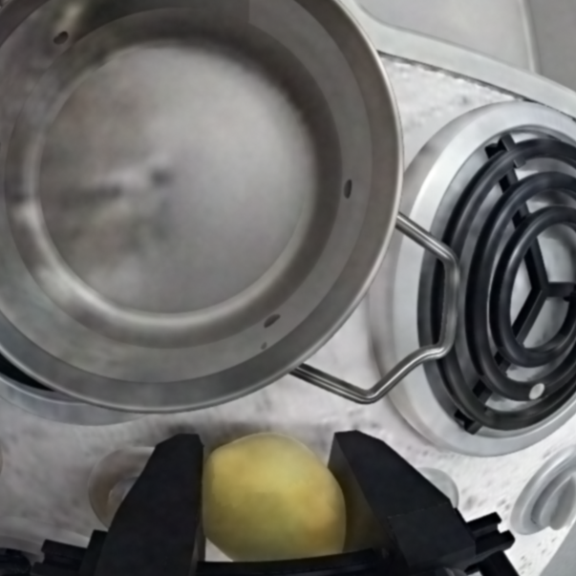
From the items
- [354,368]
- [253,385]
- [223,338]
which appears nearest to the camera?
[253,385]

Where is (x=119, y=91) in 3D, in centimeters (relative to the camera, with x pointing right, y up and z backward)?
(-4.3, 5.1, -8.2)

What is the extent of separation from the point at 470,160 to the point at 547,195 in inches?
1.52

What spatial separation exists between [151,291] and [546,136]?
0.15 metres

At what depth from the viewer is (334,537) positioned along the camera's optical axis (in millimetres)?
77

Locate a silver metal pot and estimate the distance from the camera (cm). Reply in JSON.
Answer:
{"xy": [170, 157], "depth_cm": 8.6}

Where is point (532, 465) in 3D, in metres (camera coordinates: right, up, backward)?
(0.118, -0.087, -0.142)

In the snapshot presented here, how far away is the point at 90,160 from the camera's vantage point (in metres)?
0.08

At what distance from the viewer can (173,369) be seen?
7.3 centimetres

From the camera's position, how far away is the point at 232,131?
0.09 meters

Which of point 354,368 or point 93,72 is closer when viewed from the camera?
point 93,72

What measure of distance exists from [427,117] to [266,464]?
11.3 cm

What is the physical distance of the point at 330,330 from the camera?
0.212ft

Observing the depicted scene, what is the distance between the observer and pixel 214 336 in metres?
0.09

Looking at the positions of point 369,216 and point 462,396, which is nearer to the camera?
point 369,216

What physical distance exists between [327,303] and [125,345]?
0.05 meters

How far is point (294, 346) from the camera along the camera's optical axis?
66 mm

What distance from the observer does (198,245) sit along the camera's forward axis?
91 millimetres
